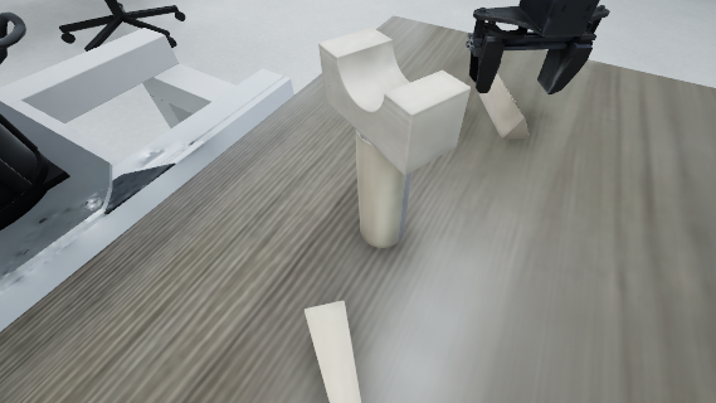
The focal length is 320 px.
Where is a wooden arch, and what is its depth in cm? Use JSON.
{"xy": [409, 129], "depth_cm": 10.7}
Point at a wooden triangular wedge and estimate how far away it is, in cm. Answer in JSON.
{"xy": [503, 110], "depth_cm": 28.1}
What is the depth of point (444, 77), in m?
0.118
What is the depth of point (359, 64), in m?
0.134
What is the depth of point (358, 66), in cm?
13.4
